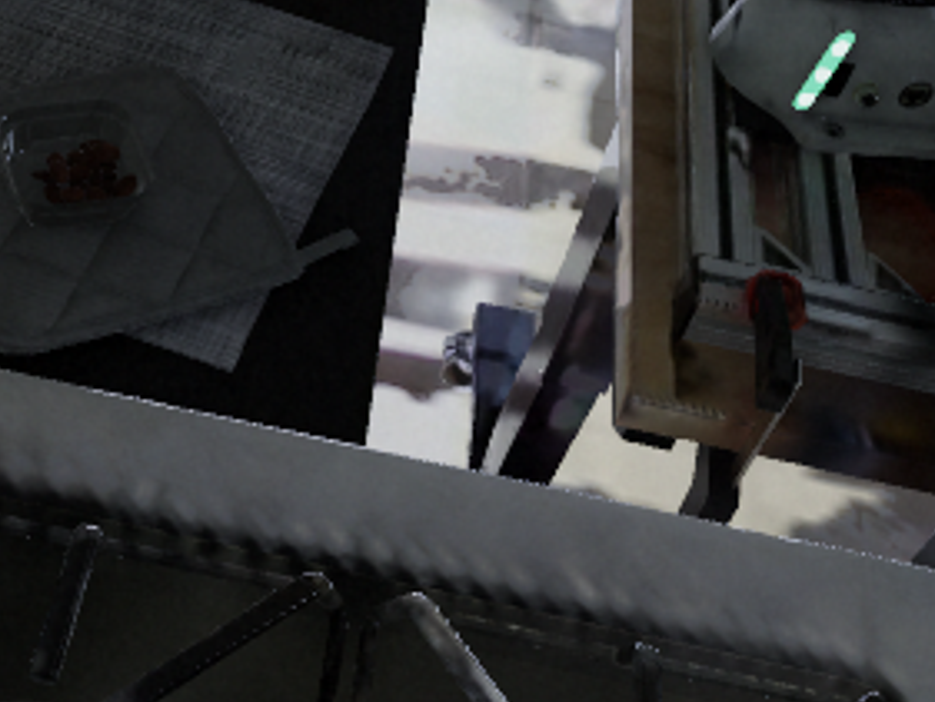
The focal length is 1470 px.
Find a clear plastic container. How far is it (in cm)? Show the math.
Location: (48, 121)
Edges: (3, 173), (149, 153)
Size in the image = sqrt((149 - 3)^2 + (173 - 153)^2) = 147 px
Actual size ≈ 9.5 cm
Depth = focal length * actual size / size in the image = 1470 * 9.5 / 147 = 95.0 cm
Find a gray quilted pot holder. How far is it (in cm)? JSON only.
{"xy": [118, 264], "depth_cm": 88.7}
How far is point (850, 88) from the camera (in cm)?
101.1
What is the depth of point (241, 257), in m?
0.91
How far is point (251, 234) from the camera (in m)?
0.92
